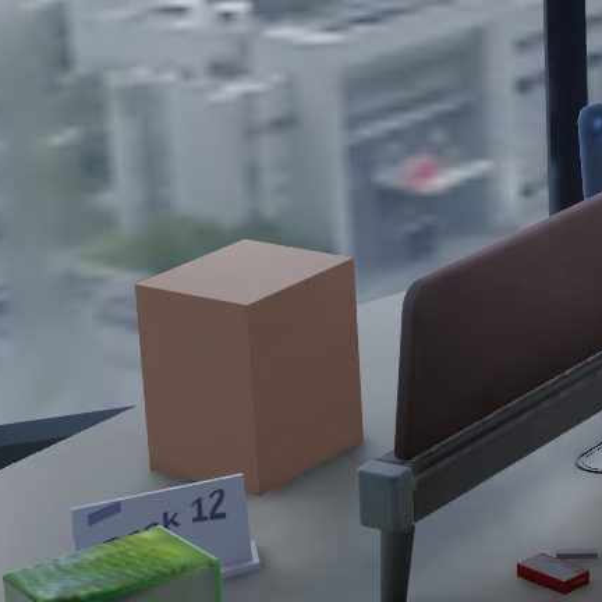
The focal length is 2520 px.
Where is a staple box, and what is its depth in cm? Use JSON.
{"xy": [565, 576], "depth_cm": 260.4}
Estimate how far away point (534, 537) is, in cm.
273.9
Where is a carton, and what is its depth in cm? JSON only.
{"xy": [257, 392], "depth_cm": 283.8}
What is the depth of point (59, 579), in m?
2.14
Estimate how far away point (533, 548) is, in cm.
271.0
